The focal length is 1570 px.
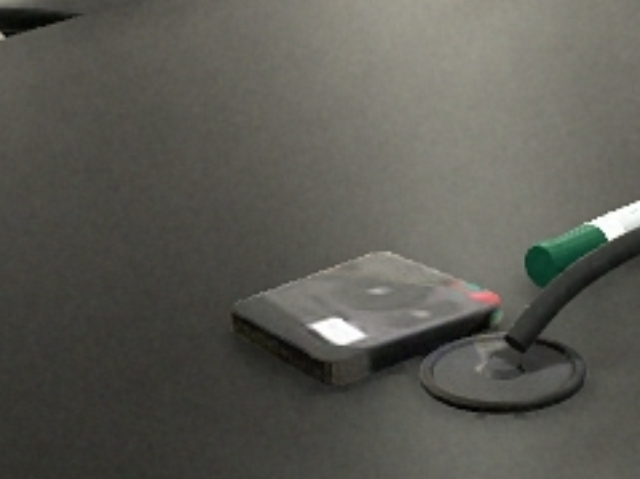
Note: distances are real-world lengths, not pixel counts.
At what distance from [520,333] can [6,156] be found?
0.395m

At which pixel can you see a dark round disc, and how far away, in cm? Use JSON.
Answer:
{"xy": [539, 378], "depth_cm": 56.7}

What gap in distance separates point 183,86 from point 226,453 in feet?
1.556

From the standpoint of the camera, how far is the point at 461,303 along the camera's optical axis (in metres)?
0.613

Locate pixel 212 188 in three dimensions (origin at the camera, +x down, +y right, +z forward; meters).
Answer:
(-0.025, -0.054, 0.796)

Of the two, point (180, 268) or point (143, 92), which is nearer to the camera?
point (180, 268)

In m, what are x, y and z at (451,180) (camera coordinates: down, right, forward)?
(-0.029, 0.065, 0.782)

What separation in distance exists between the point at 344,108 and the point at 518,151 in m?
0.132

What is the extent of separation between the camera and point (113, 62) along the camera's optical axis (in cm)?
104.5

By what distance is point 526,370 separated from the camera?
0.574 meters

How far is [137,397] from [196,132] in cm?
32.7

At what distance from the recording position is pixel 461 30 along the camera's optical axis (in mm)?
1060

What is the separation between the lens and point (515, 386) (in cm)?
56.2

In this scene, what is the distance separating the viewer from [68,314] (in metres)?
0.659

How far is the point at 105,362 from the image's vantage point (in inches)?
24.11

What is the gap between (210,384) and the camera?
0.588 m

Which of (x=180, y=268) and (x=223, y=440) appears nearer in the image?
(x=223, y=440)

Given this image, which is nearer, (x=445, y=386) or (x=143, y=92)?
(x=445, y=386)
